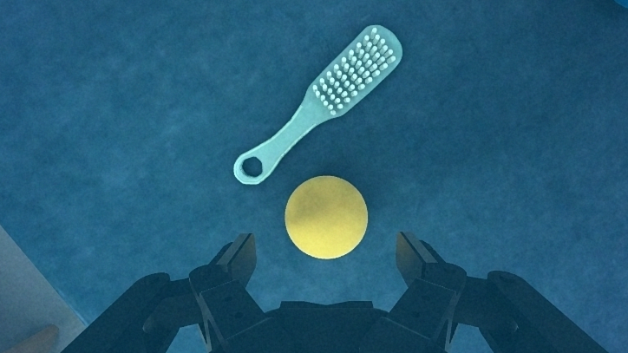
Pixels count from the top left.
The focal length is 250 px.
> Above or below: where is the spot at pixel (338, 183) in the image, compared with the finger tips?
above
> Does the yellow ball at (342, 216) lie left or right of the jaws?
right
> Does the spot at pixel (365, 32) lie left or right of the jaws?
right
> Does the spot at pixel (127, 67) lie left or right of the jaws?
left
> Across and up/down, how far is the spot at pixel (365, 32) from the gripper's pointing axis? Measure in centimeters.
3.0 centimetres right, 13.6 centimetres up
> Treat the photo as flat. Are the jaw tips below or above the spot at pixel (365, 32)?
below
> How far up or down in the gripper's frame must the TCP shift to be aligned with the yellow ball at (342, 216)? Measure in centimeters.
1.0 centimetres up
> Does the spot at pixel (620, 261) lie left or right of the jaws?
right
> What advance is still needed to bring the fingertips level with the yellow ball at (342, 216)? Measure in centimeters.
2.1 centimetres
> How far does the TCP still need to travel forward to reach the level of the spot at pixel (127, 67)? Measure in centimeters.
8.2 centimetres
